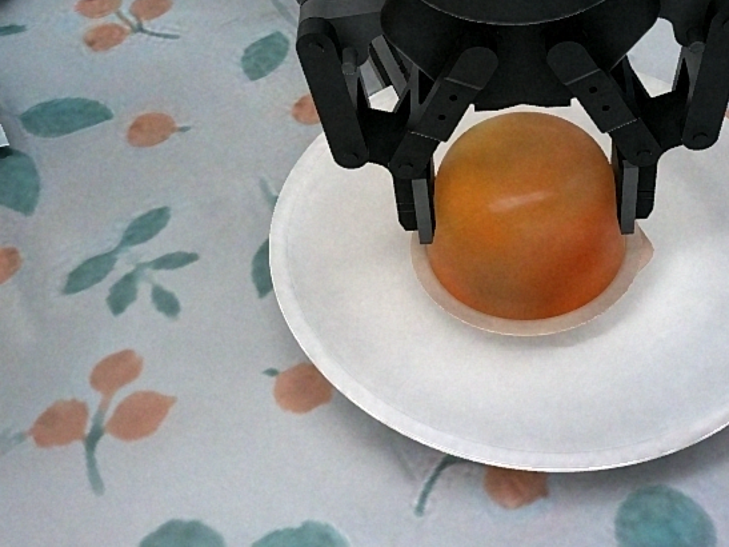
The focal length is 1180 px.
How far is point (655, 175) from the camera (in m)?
0.406
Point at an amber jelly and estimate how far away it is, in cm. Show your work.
Position in the image: (499, 227)
Edges: (492, 332), (576, 125)
Apparent span = sqrt((576 - 492)**2 + (332 - 125)**2) = 223 px
Physical span ~ 7.9 cm
Depth = focal length * physical span / apparent span = 1180 * 7.9 / 223 = 41.8 cm
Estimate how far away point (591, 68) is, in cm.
35.3
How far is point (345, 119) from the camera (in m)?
0.379
